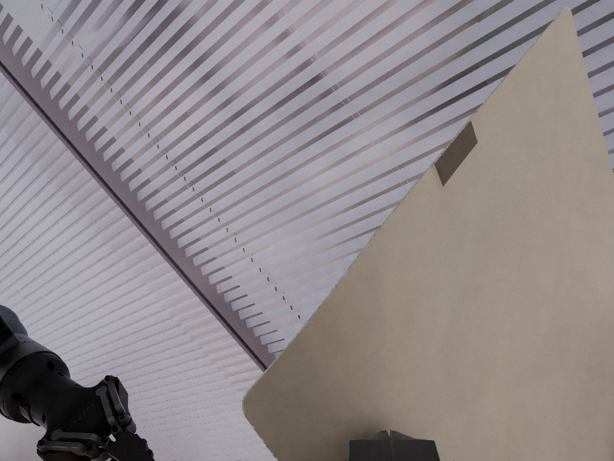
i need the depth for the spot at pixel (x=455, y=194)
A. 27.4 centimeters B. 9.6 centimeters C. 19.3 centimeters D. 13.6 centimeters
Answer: A.
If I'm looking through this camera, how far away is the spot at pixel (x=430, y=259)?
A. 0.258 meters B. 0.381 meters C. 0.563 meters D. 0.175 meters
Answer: A.
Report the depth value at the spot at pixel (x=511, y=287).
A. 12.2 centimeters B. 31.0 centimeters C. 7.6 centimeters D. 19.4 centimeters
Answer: B.
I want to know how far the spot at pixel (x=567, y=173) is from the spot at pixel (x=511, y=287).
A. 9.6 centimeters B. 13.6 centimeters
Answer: A.
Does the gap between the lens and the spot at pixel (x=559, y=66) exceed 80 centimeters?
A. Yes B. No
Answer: B.
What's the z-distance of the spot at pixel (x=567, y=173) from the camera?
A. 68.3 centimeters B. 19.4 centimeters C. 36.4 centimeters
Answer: C.
